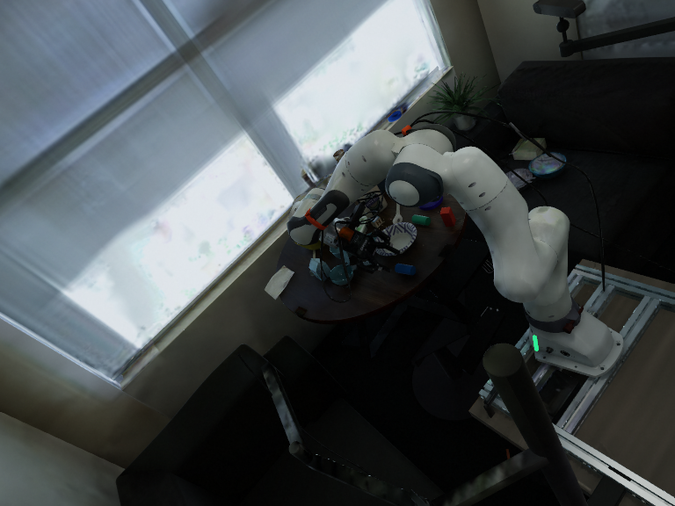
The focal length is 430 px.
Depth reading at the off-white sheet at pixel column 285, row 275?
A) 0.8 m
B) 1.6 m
B) 1.6 m

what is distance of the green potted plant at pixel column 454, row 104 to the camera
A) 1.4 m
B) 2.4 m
B) 2.4 m

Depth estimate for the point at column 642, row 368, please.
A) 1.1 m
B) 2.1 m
A) 1.1 m

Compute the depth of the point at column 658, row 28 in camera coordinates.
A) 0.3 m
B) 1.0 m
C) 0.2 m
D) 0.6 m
B) 1.0 m

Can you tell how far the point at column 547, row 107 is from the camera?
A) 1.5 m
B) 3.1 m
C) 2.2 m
C) 2.2 m

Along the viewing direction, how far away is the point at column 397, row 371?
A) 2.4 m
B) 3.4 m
A) 2.4 m

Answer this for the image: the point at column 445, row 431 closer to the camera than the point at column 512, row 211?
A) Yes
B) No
B) No

